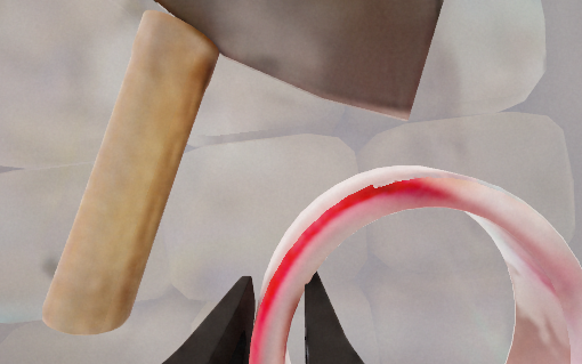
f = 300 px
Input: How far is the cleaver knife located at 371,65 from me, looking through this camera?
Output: 5.0 inches.
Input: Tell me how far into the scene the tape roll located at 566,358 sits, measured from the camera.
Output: 2.9 inches.
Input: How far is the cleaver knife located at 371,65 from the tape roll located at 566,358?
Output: 4.6 inches.
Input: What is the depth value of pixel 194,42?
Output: 4.3 inches.
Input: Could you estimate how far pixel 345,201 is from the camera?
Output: 3.2 inches.
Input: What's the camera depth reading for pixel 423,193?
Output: 3.2 inches.
